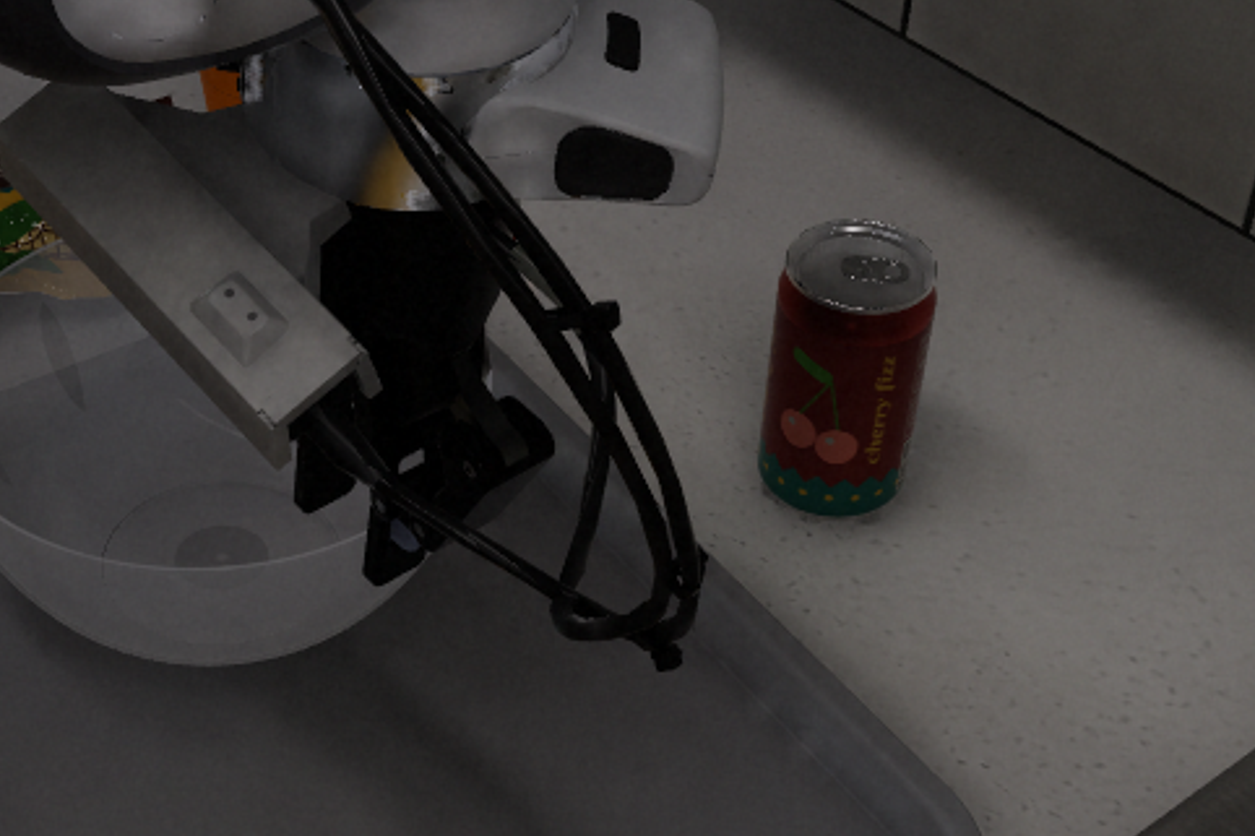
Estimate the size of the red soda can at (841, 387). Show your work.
Real size: about 11.3 cm
Endpoints: (819, 520), (869, 221)
Size in pixels = sqrt((869 - 819)^2 + (520 - 221)^2) = 303 px
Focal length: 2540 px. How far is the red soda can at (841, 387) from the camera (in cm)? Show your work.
Distance from the camera = focal length * real size / size in pixels = 2540 * 11.3 / 303 = 94.7 cm
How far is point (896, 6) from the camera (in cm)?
120.1
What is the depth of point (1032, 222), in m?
1.106
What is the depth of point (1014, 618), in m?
0.932
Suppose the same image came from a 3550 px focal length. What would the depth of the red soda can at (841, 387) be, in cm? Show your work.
Distance from the camera = focal length * real size / size in pixels = 3550 * 11.3 / 303 = 132.4 cm
